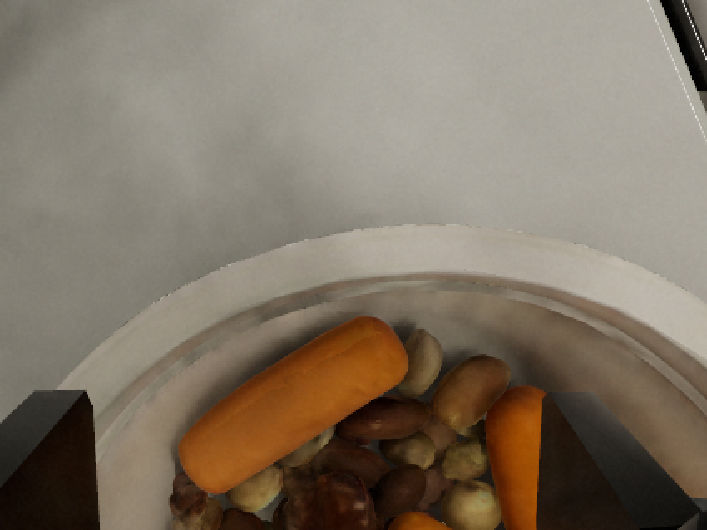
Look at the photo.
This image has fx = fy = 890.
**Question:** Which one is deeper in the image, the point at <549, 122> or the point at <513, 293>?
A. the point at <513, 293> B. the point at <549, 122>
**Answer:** B. the point at <549, 122>

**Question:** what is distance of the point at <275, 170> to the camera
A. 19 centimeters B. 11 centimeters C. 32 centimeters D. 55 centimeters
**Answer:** A. 19 centimeters

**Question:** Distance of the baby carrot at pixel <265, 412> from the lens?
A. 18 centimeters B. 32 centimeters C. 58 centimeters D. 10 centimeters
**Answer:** A. 18 centimeters

